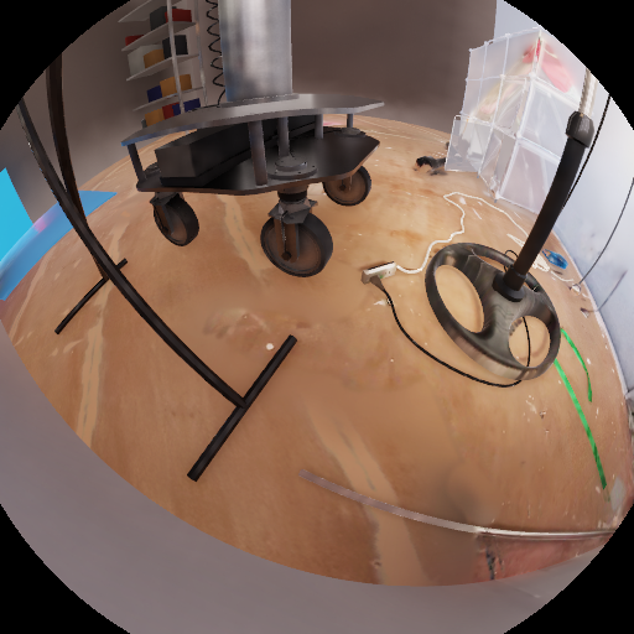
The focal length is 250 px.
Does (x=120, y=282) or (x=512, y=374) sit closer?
(x=120, y=282)

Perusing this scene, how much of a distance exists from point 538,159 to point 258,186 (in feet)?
4.171

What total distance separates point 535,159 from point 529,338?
94.3 cm

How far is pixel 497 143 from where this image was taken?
2.745 ft

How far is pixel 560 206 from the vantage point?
0.284 m

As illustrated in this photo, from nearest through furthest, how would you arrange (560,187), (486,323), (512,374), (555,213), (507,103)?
(560,187) → (555,213) → (512,374) → (486,323) → (507,103)

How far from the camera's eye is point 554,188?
0.277 meters

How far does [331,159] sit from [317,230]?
15.6cm

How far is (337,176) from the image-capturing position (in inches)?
15.13

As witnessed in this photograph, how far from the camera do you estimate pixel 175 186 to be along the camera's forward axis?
39.0 cm

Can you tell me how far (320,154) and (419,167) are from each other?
2.786ft

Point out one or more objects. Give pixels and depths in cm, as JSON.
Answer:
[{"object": "white extension socket", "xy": [385, 271], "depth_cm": 56.9}, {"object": "long thin strip", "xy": [436, 521], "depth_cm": 26.7}]

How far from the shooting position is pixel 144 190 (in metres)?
0.416

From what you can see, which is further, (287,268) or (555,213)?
(287,268)

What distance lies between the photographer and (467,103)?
3.904 feet

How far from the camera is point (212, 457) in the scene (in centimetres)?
33.3

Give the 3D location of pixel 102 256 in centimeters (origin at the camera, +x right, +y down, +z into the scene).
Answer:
(-28.5, -8.0, 24.4)

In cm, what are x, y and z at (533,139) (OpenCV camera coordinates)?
(96.7, -79.5, 63.1)
